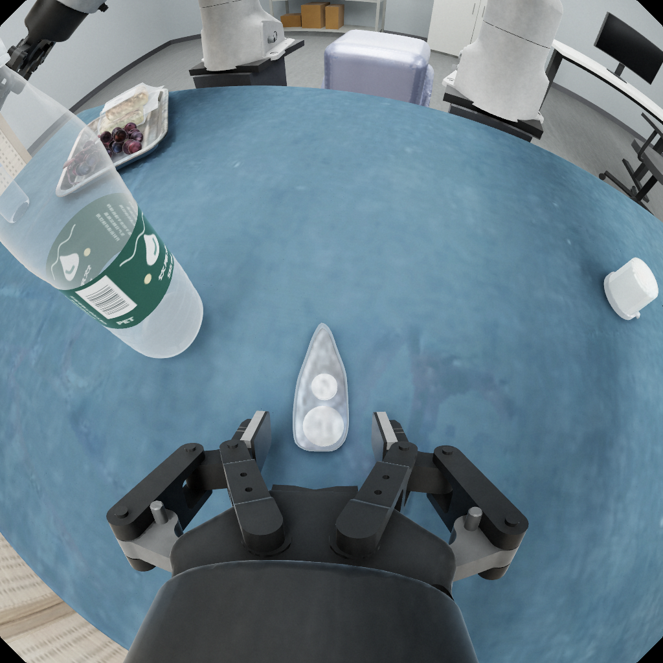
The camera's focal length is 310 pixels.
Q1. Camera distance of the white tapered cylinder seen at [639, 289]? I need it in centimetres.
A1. Roughly 19 cm.

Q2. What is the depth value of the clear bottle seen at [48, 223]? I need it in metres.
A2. Roughly 0.08 m.

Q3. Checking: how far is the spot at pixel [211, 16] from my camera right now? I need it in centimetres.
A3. Roughly 31 cm.

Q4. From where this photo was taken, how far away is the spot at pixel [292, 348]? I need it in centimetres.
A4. Roughly 22 cm.

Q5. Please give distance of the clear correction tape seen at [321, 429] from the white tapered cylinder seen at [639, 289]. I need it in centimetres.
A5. Roughly 32 cm.

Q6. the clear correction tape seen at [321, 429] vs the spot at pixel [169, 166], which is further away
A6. The spot at pixel [169, 166].

